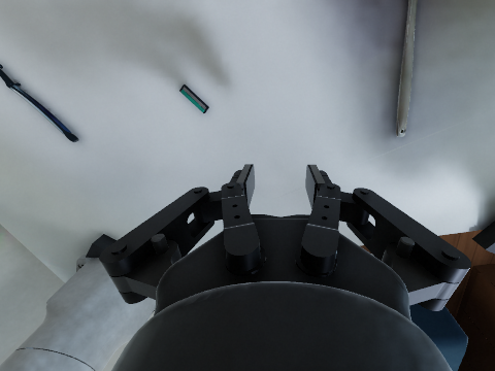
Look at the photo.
- Which of the toothbrush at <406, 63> or the razor handle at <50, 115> is nearest the gripper's fingertips?
= toothbrush
- how far ahead along the gripper direction is the blade cartridge at <188, 94>
Measure in mm. Number only.
= 123
- To get my fingers lined up with the blade cartridge at <188, 94>, which way and how far do I move sideways? Measure in mm. Number only. Positive means right.
= -118
- In the approach direction, what's the distance between the fingertips and pixel <356, 64>? Measure in mm. Number only.
= 124
- Measure the gap from the fingertips to pixel <121, 211>. Measure in mm. Number only.
= 336
- If the hand keeps moving straight where it points, how far until the fingertips are level with pixel <112, 160>? Measure in mm. Number only.
= 130
- My fingers vs pixel <356, 64>: how far apart, left to right? Measure in mm. Number only. Count right as positive.
= 88
